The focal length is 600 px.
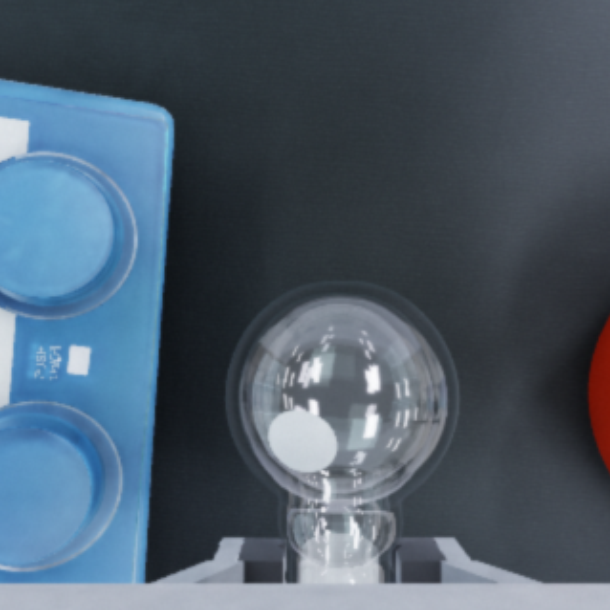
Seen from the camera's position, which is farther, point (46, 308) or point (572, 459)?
point (572, 459)

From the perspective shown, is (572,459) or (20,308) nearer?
(20,308)

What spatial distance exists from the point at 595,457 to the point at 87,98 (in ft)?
0.580

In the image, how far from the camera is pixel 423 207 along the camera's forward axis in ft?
0.609

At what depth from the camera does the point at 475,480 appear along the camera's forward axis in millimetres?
183

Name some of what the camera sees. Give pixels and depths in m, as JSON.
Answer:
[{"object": "round bottom flask", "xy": [306, 385], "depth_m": 0.108}]

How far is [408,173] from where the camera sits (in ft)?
0.611

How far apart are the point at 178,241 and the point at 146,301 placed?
0.116ft

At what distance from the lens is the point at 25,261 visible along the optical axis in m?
0.140

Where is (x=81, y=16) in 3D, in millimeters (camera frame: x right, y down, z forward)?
(-71, -92, 192)

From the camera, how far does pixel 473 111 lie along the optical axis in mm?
186

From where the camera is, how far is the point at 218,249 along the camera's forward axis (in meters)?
0.188

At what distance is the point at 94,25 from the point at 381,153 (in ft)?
0.328

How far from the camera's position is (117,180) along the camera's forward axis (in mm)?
157

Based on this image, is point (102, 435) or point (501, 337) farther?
point (501, 337)

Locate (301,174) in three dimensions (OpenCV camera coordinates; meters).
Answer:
(-0.001, -0.041, 0.188)

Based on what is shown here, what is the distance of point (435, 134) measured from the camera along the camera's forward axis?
18.6 centimetres

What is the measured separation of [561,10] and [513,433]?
131mm
